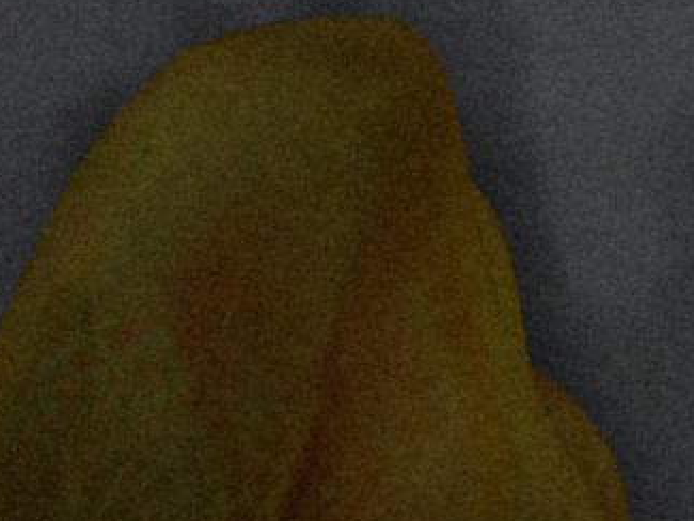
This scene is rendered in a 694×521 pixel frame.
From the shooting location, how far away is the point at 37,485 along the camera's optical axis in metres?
0.122

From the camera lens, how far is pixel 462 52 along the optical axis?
6.61 inches

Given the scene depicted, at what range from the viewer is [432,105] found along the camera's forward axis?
142 mm

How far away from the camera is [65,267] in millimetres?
124

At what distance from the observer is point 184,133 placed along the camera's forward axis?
0.127 metres

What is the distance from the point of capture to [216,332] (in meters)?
0.128

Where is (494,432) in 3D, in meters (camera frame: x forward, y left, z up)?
(0.152, -0.015, -0.017)

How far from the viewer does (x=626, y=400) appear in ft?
0.594

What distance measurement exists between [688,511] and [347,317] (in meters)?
0.071

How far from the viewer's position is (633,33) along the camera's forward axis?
166 mm

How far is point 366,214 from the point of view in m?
0.135

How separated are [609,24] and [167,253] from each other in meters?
0.065

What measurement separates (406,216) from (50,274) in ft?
0.107

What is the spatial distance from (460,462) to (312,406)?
0.022m

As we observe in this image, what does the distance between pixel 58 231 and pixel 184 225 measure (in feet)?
0.036

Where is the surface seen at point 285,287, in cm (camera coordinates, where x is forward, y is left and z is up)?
(13.1, 0.5, -0.2)

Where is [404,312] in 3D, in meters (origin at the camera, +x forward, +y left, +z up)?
(0.141, -0.005, -0.005)
